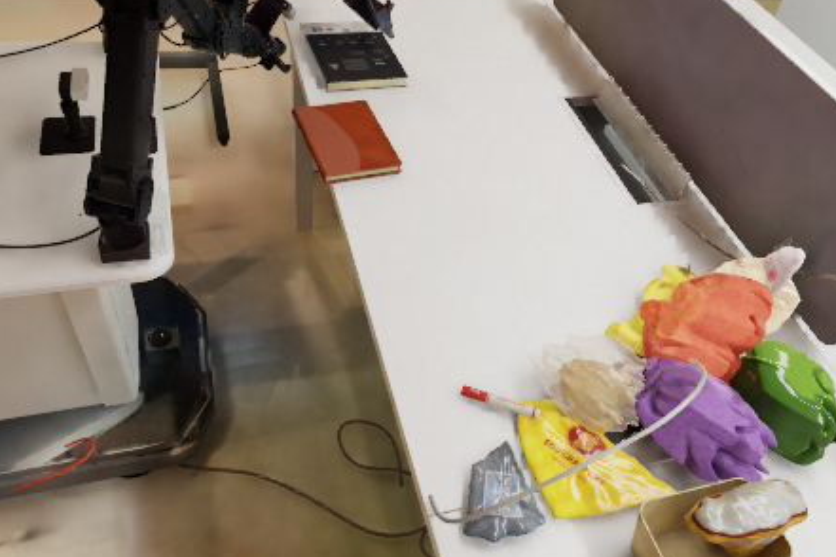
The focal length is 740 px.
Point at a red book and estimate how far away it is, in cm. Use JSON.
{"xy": [334, 143], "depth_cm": 137.8}
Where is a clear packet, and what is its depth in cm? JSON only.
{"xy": [573, 372], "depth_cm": 101.3}
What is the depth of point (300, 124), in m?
1.41
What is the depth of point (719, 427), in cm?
94.9
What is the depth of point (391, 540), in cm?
165.1
